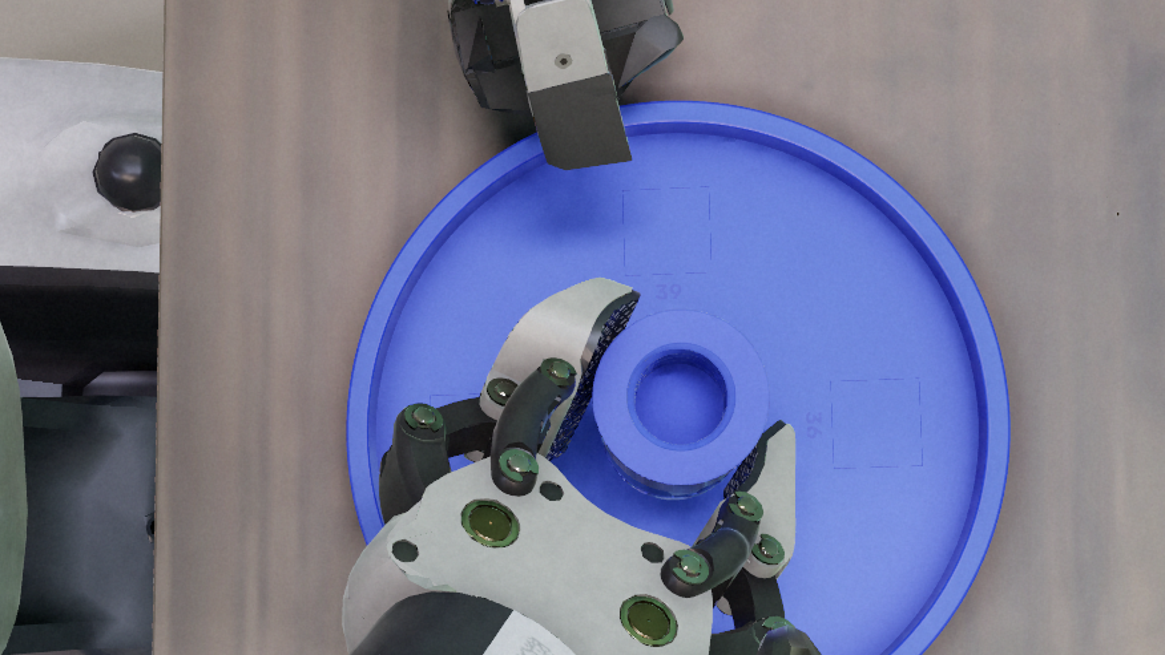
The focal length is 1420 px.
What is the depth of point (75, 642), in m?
0.922
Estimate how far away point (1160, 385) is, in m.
0.440
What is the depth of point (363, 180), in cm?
45.9
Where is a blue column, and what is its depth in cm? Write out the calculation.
Pixel: (677, 388)
Endpoints: (615, 462), (743, 334)
Apparent span = sqrt((743 - 615)^2 + (462 - 334)^2) = 181 px
Physical span ≈ 4.4 cm
Distance = focal length * physical span / apparent span = 1420 * 4.4 / 181 = 34.5 cm
